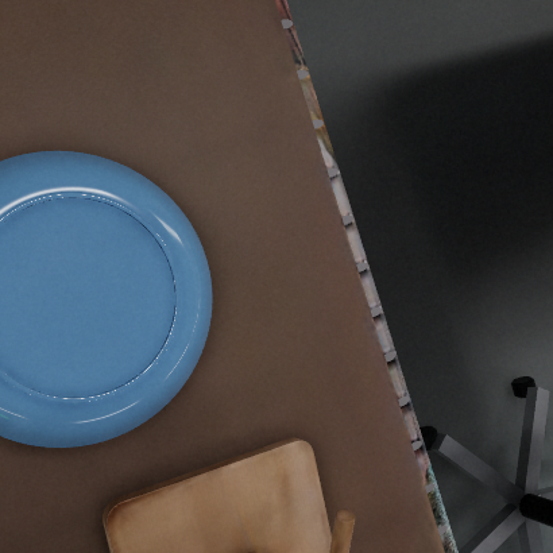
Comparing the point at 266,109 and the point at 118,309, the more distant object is the point at 266,109.
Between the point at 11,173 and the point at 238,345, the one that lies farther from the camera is the point at 238,345.
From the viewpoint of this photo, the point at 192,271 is 17.0 inches away.
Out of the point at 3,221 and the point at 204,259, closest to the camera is the point at 3,221.
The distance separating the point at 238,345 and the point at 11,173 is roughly 7.7 inches.
